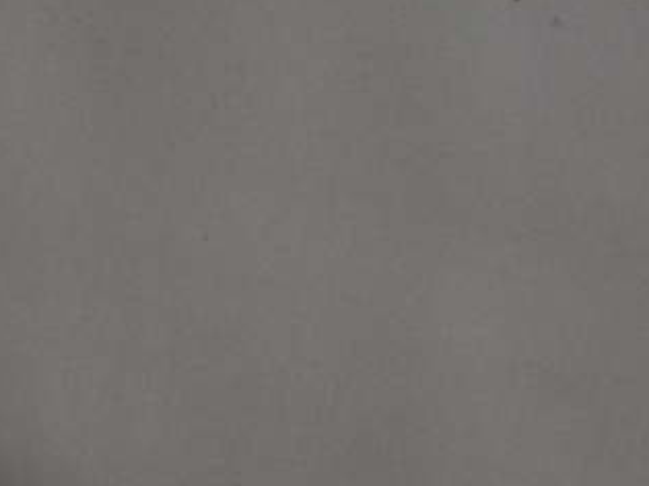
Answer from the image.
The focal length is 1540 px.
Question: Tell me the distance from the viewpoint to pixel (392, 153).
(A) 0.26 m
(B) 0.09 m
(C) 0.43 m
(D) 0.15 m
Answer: C

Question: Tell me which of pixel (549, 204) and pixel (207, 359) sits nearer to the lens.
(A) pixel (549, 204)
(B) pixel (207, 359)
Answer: A

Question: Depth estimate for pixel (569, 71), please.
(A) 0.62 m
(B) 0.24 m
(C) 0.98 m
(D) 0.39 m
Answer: D

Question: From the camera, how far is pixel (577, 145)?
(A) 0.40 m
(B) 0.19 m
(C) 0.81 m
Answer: A

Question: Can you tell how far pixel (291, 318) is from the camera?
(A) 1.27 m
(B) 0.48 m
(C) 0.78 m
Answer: B

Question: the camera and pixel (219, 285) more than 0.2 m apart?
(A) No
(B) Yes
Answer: B

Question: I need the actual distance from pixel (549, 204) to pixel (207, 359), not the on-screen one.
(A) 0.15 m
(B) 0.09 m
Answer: A

